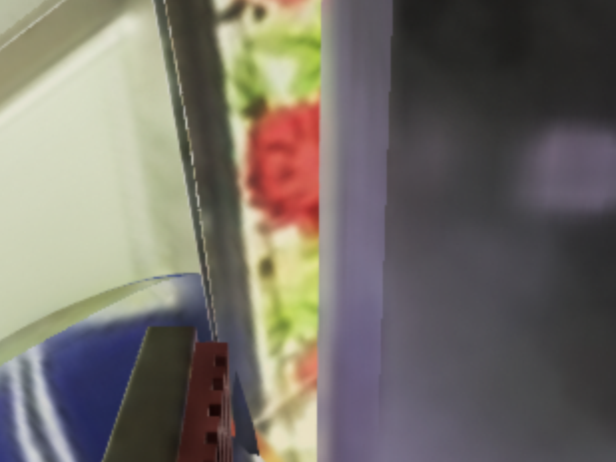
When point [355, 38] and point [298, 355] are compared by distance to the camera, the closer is point [355, 38].
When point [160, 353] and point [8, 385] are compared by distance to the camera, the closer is point [160, 353].
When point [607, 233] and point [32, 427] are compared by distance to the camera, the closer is point [607, 233].
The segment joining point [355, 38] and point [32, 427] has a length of 2.8in.
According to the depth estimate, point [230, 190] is 6.1in from the camera.
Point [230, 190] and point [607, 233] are 1.8in apart.
